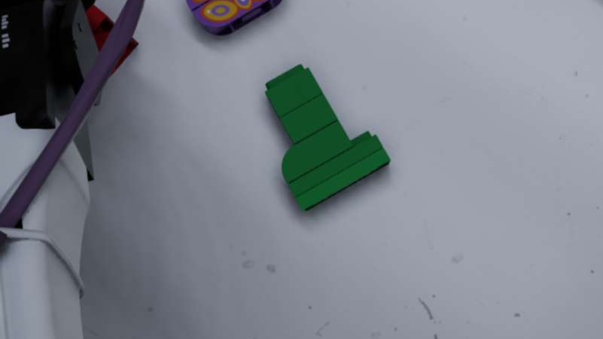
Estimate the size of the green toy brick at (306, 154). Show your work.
Physical size ≈ 4.6 cm
Opposite edges: (281, 169), (345, 132)
Size in pixels = √((345 - 281)² + (169 - 132)²) = 74 px
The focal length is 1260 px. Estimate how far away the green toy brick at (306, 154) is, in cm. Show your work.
Depth = focal length · physical size / size in pixels = 1260 · 4.6 / 74 = 78.3 cm
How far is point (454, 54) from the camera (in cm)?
83.4
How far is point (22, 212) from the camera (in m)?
0.432
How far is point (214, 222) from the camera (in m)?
0.818
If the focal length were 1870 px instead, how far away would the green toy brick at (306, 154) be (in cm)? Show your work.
Depth = focal length · physical size / size in pixels = 1870 · 4.6 / 74 = 116.2 cm
